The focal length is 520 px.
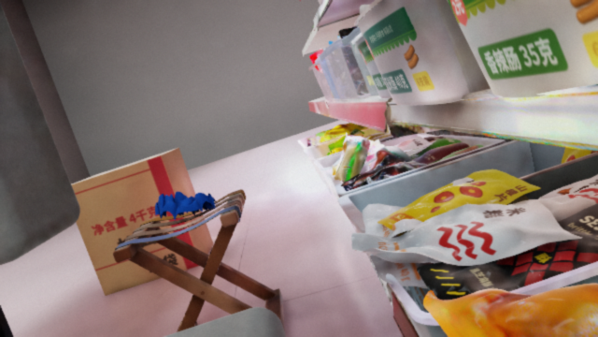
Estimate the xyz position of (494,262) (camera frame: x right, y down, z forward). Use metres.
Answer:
(0.156, 0.075, 0.417)

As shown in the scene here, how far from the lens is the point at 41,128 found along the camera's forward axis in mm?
581

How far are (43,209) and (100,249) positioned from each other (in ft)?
4.73

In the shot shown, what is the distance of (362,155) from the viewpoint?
39.90 inches

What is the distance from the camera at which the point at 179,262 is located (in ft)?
6.17

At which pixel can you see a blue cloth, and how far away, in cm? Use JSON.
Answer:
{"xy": [187, 202], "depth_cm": 112.4}

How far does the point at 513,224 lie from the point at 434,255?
0.235ft

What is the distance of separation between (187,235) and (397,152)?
109.1cm

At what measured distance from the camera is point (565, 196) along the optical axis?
18.97 inches

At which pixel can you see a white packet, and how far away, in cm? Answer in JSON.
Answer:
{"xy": [467, 227], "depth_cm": 46.2}

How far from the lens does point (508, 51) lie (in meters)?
0.30

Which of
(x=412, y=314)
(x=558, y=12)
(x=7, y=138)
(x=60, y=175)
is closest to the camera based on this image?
(x=558, y=12)

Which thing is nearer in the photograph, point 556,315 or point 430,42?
point 556,315

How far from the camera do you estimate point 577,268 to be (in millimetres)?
362

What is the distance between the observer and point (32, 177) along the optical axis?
526 mm

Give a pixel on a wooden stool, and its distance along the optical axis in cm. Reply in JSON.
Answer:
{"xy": [235, 202], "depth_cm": 110.3}

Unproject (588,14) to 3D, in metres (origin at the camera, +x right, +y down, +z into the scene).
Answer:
(0.126, -0.067, 0.228)

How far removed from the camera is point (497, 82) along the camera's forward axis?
336 mm

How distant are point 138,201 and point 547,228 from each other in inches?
63.96

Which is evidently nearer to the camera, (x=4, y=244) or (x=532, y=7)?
(x=532, y=7)
